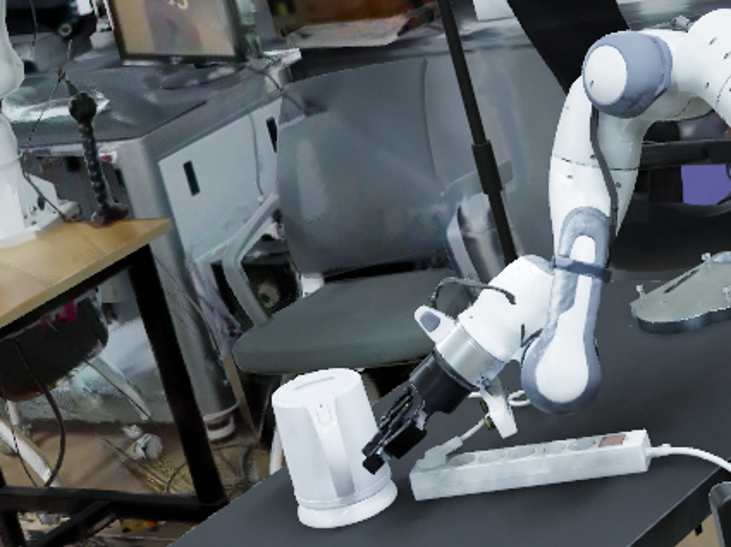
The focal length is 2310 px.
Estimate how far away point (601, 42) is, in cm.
276.7
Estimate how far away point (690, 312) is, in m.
3.474
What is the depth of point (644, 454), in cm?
301.3
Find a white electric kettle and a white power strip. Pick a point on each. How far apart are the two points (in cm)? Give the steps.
White electric kettle: pixel (315, 460), depth ≈ 307.9 cm
White power strip: pixel (628, 448), depth ≈ 301.2 cm
Difference in the image plane ≈ 41.1 cm
Depth difference = 307.9 − 301.2 = 6.7 cm
Straight-line distance = √(difference in the image plane² + depth difference²) = √(41.1² + 6.7²) = 41.6 cm
